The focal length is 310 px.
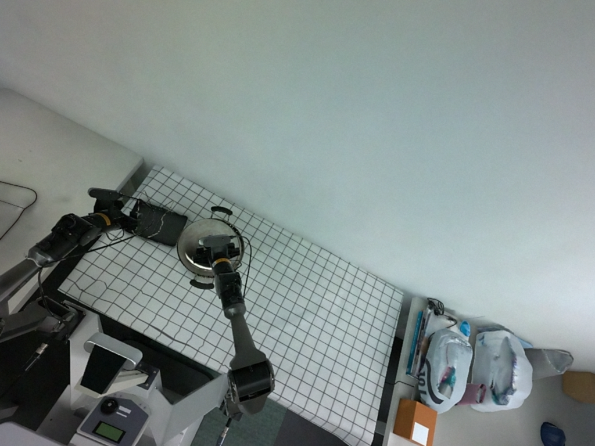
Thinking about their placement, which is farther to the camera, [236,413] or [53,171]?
[53,171]

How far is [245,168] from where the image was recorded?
1.07 m

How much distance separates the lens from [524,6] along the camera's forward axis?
1.478 ft

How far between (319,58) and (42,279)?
1118 millimetres

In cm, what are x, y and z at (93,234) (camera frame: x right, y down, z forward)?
(-50.1, 2.9, 75.2)

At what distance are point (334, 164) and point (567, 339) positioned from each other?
1.19 metres

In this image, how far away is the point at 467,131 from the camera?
2.119 feet

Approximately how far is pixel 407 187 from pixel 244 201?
2.197 ft

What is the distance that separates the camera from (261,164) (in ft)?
3.33

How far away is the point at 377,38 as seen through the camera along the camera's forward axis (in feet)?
1.85

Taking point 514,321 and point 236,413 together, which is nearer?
point 236,413

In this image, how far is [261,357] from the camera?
2.270 ft

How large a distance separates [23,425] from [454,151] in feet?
6.79

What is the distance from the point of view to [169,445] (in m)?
0.99

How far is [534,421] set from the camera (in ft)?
4.30

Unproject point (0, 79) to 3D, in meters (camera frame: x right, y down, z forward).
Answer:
(-1.160, -0.560, 1.195)

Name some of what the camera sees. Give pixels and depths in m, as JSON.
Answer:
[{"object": "white plastic bag", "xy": [438, 387], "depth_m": 1.095}, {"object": "dark blue pouch", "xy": [559, 438], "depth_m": 1.259}, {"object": "brown cardboard box", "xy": [419, 431], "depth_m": 1.056}]

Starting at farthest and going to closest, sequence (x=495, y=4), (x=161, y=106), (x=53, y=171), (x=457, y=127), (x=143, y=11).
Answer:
(x=53, y=171), (x=161, y=106), (x=143, y=11), (x=457, y=127), (x=495, y=4)
